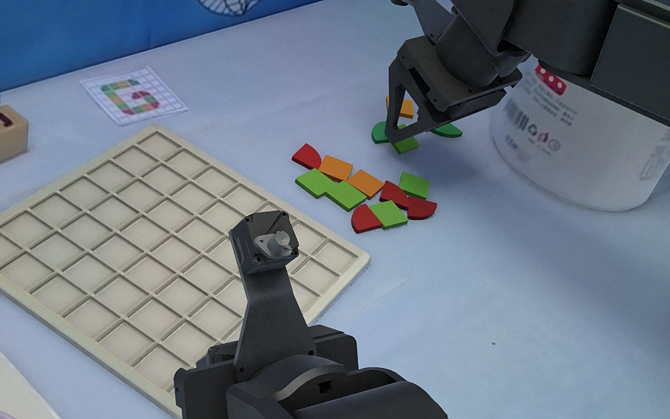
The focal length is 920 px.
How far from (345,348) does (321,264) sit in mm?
201

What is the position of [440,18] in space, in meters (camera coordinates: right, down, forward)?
(0.089, -0.161, 0.774)

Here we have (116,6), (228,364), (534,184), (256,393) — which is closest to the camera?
(256,393)

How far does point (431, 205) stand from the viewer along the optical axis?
0.788 meters

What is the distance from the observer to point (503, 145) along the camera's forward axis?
2.892 feet

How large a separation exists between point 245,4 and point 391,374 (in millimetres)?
581

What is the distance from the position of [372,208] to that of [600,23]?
0.768 feet

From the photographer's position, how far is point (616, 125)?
80.0 cm

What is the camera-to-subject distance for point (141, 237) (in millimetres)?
670

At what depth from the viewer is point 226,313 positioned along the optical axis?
637 mm

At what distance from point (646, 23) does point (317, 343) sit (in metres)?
0.319

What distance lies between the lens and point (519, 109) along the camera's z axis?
2.813 ft

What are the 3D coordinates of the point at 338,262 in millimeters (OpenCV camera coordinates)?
(3, 41, 706)

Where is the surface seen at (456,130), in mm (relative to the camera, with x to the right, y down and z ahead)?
(117, -76, 887)

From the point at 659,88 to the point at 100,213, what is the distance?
1.335ft

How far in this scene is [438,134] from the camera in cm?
88.0

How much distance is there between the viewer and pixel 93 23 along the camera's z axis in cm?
79.4

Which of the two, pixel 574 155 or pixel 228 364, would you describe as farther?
pixel 574 155

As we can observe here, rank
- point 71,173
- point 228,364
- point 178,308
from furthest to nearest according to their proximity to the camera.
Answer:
1. point 71,173
2. point 178,308
3. point 228,364

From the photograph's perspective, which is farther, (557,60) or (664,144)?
(664,144)

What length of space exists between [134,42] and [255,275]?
17.92 inches

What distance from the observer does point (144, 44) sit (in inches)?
34.21

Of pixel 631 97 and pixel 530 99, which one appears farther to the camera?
pixel 530 99
